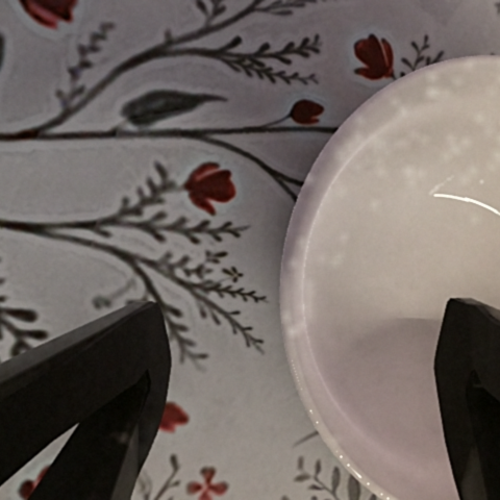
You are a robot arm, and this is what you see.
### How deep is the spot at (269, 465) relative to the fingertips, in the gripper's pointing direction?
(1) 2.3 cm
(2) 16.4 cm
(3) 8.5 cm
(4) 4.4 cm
(4) 4.4 cm

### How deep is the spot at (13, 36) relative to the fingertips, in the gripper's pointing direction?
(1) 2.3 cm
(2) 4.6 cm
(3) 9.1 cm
(3) 9.1 cm

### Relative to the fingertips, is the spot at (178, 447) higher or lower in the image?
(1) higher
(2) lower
(2) lower

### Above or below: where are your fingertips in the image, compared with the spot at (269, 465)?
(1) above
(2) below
(1) above

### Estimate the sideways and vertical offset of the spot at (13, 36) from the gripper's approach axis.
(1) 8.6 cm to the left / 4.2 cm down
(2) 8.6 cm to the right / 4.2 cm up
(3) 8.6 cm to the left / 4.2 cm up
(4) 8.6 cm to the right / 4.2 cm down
(3) 8.6 cm to the left / 4.2 cm up

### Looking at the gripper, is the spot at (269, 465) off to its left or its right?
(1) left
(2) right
(1) left

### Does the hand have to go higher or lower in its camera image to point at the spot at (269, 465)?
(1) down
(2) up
(1) down

